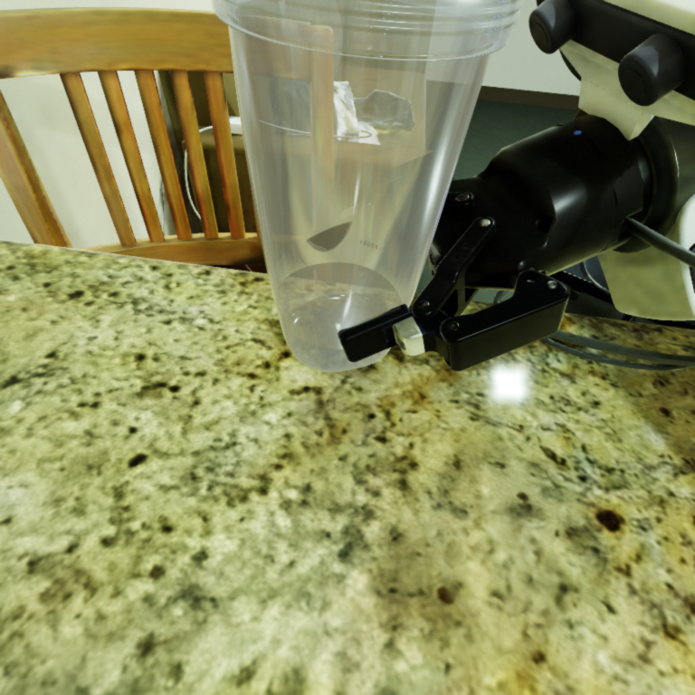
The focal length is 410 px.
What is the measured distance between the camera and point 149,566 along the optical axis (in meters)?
0.178

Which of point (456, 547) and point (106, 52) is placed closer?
point (456, 547)

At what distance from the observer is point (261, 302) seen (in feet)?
0.952

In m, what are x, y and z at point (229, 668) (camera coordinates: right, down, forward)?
(-0.045, 0.121, 0.157)

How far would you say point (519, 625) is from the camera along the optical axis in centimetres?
17.1

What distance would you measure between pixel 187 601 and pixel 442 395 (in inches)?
6.39

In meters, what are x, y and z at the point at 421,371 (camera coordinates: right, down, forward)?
(0.046, 0.015, 0.257)

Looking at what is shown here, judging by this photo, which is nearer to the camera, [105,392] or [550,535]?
[550,535]

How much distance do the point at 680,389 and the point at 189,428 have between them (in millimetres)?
295

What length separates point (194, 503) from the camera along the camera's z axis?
19.6 centimetres

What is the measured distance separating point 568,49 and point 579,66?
1.1cm

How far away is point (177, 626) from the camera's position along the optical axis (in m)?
0.164

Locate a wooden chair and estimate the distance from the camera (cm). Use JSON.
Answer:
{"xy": [174, 44], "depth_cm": 54.7}

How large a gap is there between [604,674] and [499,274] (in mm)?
176

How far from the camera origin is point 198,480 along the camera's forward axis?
204 mm

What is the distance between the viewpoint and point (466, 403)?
0.797 ft

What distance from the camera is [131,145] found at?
615 millimetres

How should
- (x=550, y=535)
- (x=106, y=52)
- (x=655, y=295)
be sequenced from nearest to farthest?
(x=550, y=535)
(x=655, y=295)
(x=106, y=52)
